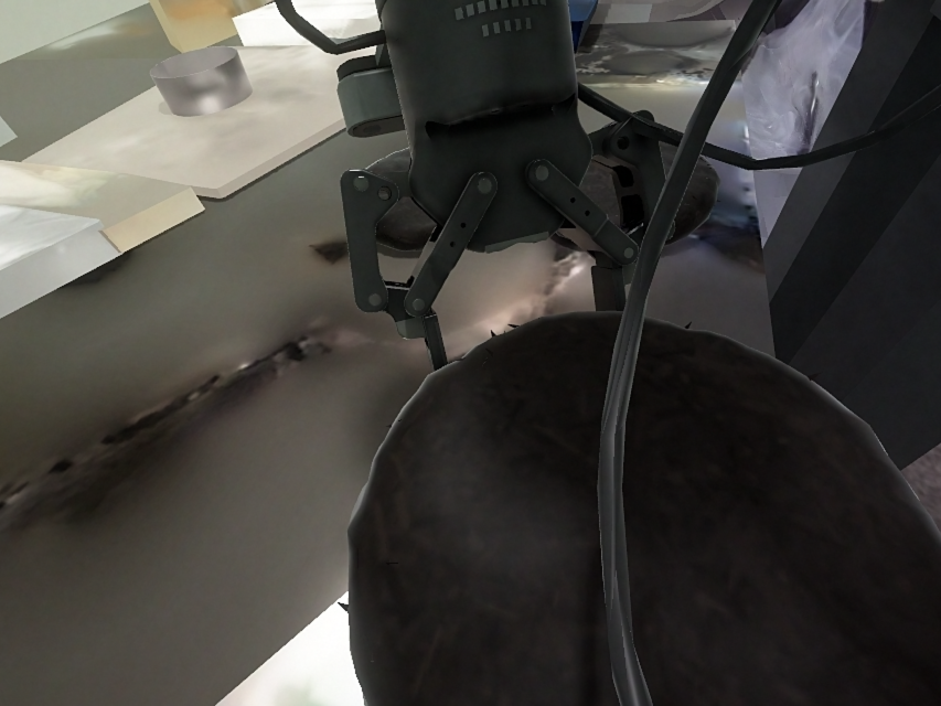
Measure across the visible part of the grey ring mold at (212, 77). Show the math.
Actual span ≈ 15.5 cm
Edges: (162, 95), (244, 67)
Span in pixels = √((244 - 162)² + (95 - 67)²) = 87 px
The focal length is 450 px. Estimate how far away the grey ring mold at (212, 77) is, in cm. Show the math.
Depth = focal length × actual span / span in pixels = 450 × 15.5 / 87 = 80.2 cm
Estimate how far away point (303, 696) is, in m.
0.239
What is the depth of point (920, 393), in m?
0.506
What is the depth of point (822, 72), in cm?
106.4
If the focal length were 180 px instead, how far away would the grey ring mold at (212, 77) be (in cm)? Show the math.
Depth = focal length × actual span / span in pixels = 180 × 15.5 / 87 = 32.1 cm
